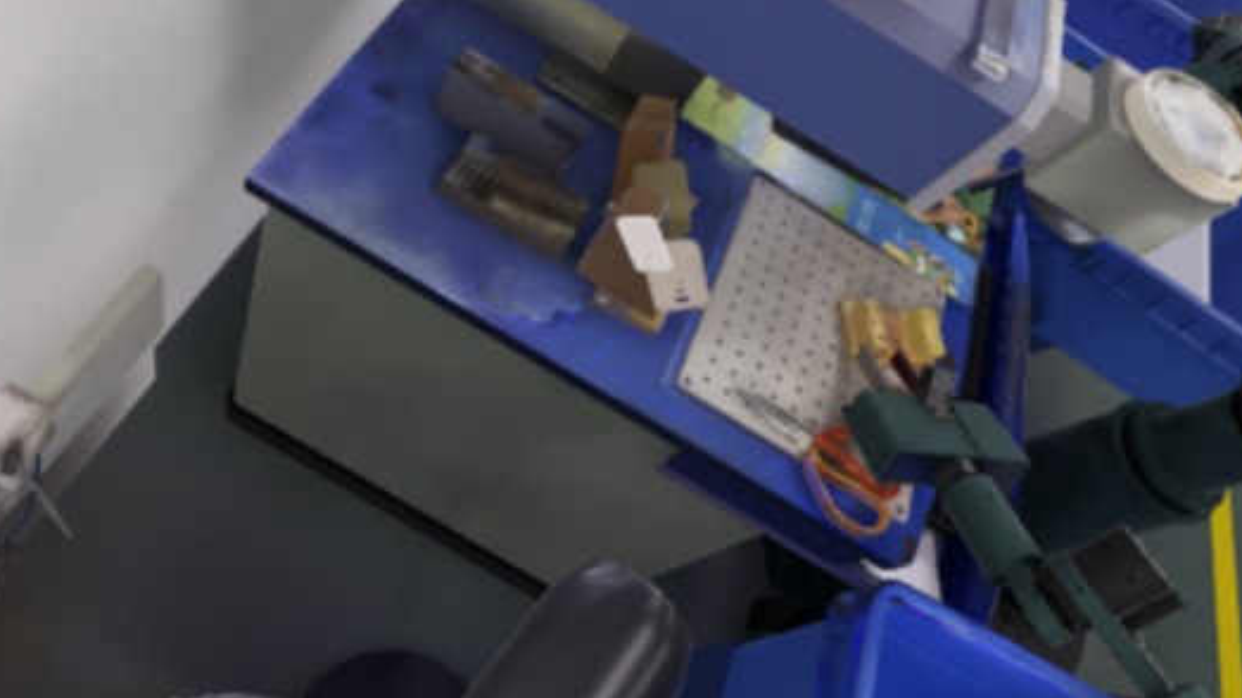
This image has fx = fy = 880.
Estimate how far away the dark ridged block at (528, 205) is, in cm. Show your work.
Physical span ≈ 14.0 cm
Opposite edges: (453, 160), (574, 233)
Apparent span = √((574 − 453)² + (233 − 160)²) = 141 px
Depth = focal length × physical span / apparent span = 880 × 14.0 / 141 = 87.4 cm
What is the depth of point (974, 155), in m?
0.67
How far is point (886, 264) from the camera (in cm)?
103.8
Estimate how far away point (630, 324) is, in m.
0.88
